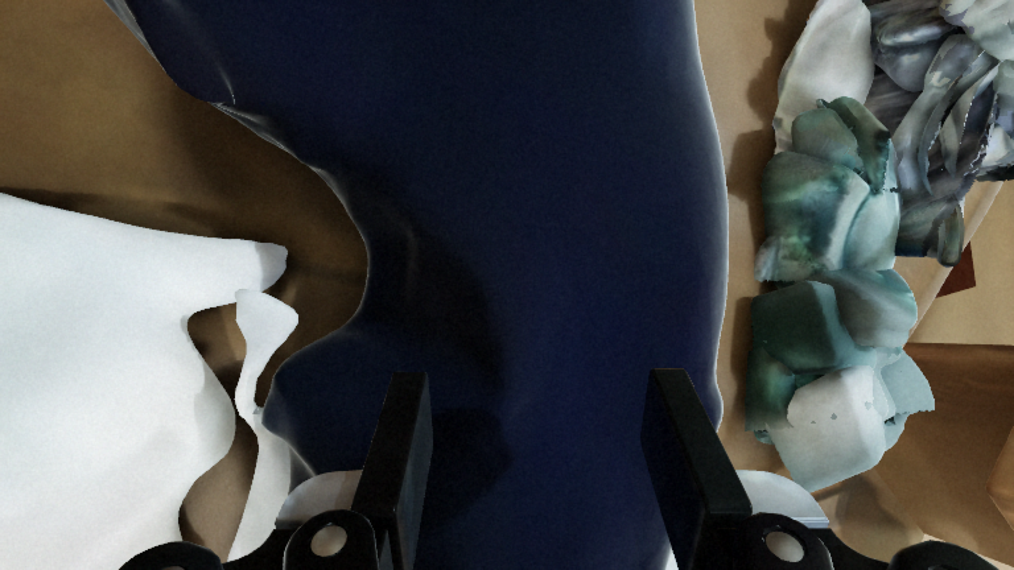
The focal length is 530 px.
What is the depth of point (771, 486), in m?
0.086
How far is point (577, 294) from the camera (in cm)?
15.9
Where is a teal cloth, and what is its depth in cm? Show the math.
Pixel: (823, 308)
Endpoints: (794, 120), (849, 477)
Size in pixels = √((849 − 794)² + (477 − 120)²) = 361 px
Real size ≈ 17.5 cm
Distance from the camera = focal length × real size / size in pixels = 530 × 17.5 / 361 = 25.7 cm
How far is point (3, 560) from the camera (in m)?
0.154
